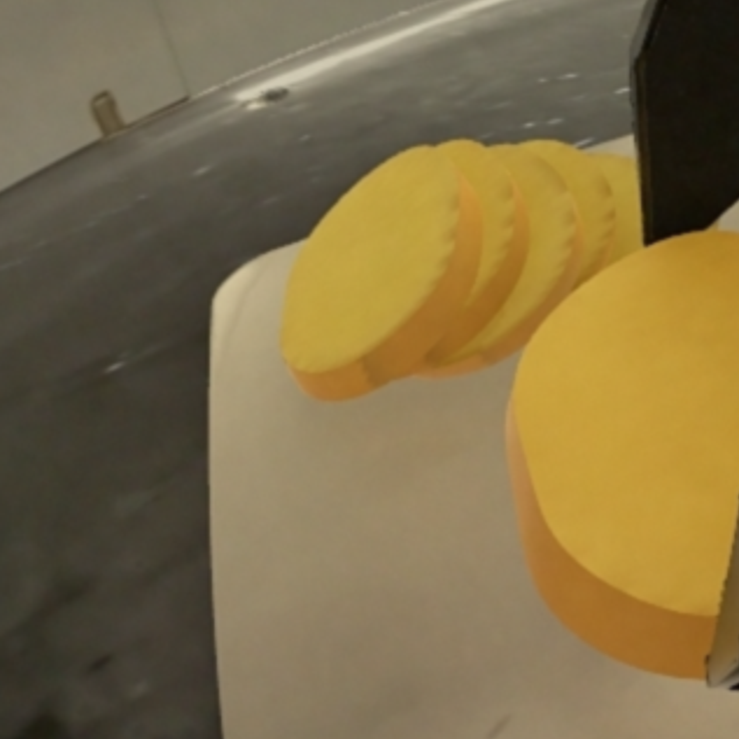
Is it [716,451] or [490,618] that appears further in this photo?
[490,618]

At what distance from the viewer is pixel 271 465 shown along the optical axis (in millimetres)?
148

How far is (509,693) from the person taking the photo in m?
0.10

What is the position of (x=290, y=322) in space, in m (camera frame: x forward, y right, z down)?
(0.161, -0.017, -0.010)

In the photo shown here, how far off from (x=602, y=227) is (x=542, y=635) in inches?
3.21

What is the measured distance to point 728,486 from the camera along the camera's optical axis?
0.230ft

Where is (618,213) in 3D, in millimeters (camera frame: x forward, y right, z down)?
(159, 55, -35)

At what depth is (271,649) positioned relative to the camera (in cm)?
11.5

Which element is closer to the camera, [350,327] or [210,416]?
[350,327]

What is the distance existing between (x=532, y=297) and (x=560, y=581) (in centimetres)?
6.9

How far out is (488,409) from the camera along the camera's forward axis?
0.466ft

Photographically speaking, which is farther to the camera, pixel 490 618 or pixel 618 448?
pixel 490 618

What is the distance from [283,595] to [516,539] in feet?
0.13

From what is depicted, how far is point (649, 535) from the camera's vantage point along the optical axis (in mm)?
71

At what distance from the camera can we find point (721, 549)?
0.215 ft

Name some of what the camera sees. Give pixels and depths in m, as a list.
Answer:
- potato slice [350,313]: 0.146 m

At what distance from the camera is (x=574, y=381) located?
0.299 feet
